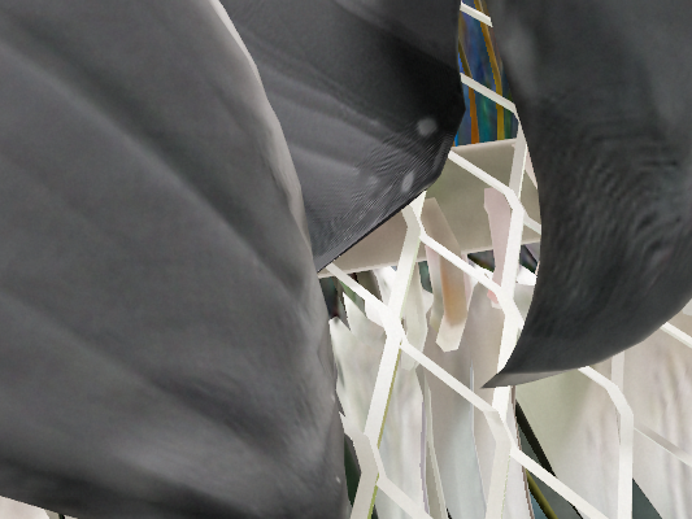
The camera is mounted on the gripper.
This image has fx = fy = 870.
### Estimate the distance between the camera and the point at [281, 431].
3.5 in

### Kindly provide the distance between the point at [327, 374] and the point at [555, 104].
2.0 in

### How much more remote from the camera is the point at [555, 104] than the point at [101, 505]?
1.5 in

